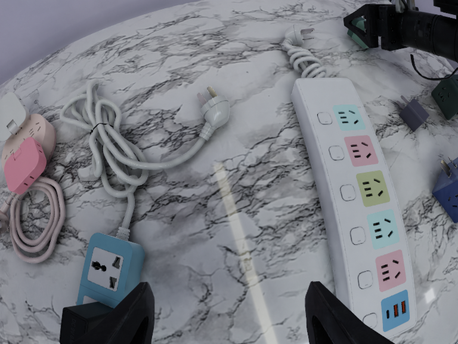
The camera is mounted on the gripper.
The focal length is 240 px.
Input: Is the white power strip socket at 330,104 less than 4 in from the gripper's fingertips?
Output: No
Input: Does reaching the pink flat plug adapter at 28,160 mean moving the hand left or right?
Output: I'm going with left.
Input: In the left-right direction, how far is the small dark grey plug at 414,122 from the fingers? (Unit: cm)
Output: 25.3 cm to the right or so.
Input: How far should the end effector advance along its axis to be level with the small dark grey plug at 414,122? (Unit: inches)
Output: About 7.6 in along the axis.
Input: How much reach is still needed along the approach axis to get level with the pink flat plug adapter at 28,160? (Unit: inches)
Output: 5.5 in.
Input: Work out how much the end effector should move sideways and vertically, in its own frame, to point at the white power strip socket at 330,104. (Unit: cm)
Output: Move the gripper 11.4 cm to the right and 4.9 cm up.
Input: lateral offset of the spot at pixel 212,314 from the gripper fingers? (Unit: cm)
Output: Close to 1.7 cm to the left.
